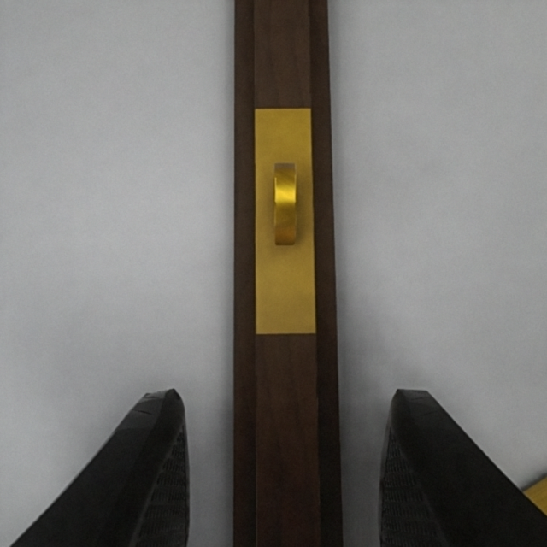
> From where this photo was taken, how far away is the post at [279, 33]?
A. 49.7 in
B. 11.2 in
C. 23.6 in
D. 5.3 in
D
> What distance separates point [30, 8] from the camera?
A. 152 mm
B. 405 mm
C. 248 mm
A
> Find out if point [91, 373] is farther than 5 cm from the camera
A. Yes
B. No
A
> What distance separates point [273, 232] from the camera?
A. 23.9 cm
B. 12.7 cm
B
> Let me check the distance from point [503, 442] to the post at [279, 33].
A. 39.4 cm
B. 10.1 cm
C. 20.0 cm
B
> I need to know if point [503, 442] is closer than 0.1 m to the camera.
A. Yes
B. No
B
